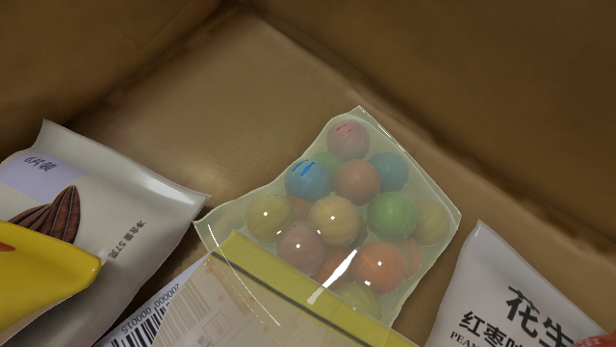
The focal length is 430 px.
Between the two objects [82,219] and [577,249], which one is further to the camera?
[577,249]

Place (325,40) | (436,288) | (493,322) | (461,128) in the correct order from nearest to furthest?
(493,322) < (436,288) < (461,128) < (325,40)

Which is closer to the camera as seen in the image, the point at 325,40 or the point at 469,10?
the point at 469,10

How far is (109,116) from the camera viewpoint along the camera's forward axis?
0.630 feet

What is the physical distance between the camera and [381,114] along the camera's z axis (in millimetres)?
206

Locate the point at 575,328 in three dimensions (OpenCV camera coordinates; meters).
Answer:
(0.091, 0.053, 0.146)

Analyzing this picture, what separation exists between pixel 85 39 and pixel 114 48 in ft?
0.049

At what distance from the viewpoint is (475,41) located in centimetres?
16.0

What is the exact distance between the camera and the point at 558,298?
0.496 ft

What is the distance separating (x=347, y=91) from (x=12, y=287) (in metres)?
0.155

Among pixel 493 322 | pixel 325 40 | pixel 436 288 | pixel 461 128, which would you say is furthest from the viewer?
pixel 325 40

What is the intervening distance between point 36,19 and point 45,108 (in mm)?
38

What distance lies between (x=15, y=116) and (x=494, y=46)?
0.606 feet

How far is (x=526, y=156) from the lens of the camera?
18.1 cm

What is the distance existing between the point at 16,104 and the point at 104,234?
0.071 meters

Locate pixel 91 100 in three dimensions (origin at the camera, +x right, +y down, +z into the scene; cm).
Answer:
(-9.8, -3.3, 19.4)

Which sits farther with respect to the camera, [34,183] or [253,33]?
[253,33]

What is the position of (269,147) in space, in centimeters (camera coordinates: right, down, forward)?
(-1.7, -1.1, 19.1)

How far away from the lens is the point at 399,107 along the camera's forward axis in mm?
210

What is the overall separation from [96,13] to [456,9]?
5.51 inches

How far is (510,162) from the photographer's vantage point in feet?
0.620

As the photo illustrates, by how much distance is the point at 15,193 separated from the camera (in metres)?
0.146

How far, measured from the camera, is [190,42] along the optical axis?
0.217m
